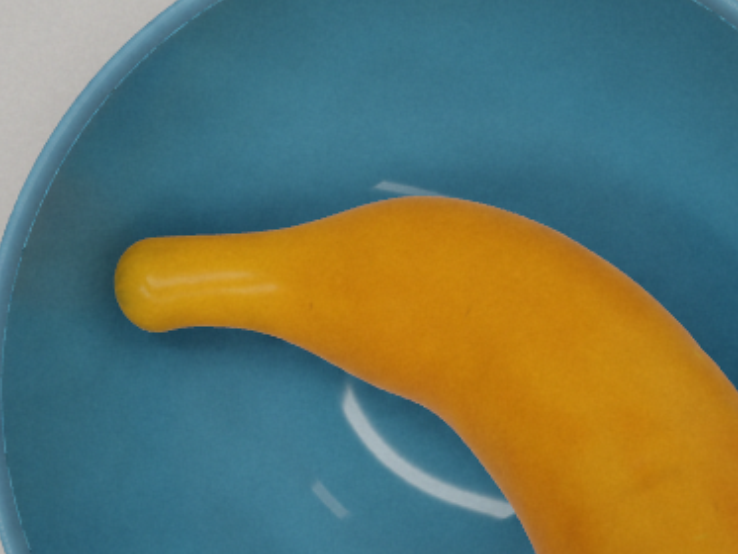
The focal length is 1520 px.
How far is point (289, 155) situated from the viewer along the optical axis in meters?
0.278

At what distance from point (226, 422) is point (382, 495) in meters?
0.033

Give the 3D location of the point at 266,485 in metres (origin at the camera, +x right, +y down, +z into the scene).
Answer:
(-0.019, 0.039, 0.285)

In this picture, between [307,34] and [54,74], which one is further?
[54,74]

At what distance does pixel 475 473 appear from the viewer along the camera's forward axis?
28.9 centimetres

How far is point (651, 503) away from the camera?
0.688 feet

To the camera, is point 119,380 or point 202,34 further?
point 119,380

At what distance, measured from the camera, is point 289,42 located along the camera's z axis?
0.847 feet

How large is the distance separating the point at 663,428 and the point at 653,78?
0.229ft

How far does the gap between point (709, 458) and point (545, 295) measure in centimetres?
3.6

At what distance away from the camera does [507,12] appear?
0.843 ft

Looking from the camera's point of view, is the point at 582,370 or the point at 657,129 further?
the point at 657,129

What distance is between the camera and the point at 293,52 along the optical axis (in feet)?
0.856

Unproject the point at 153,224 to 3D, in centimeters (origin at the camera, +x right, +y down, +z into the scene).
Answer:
(-3.8, -0.9, 26.8)

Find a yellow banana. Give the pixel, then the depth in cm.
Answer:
(616, 491), 21.3 cm

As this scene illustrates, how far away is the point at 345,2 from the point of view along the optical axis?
0.253 metres

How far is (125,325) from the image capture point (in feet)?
0.883

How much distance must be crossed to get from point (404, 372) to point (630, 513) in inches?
1.90
